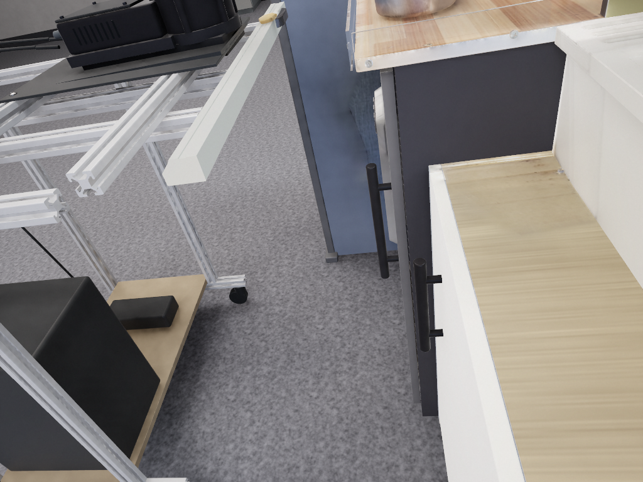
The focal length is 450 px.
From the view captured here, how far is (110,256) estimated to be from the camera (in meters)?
1.303

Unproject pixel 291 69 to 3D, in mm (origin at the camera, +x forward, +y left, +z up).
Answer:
(831, 56, 315)

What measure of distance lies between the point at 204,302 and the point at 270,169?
2.004 feet

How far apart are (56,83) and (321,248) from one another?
0.739 m

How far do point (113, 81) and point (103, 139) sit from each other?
0.505 feet

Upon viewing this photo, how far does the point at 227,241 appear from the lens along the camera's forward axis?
1.253 m

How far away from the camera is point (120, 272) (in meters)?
1.235

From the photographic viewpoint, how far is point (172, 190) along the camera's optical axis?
857 mm

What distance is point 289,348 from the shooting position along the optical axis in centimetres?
92.4

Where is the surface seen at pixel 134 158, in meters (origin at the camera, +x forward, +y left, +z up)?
(1.816, 0.755, 0.332)

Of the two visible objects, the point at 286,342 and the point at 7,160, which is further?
the point at 286,342

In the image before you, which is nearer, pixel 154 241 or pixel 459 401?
pixel 459 401

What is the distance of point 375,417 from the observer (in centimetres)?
77.5

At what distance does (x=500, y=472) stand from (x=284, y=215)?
111.2cm

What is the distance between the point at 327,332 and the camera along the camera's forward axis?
93.9cm

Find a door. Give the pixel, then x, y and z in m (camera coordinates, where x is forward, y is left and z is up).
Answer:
(387, 88), at (0.418, -0.061, 0.142)

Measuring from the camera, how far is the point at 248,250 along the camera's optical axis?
1.205m

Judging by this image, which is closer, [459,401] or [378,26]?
[459,401]
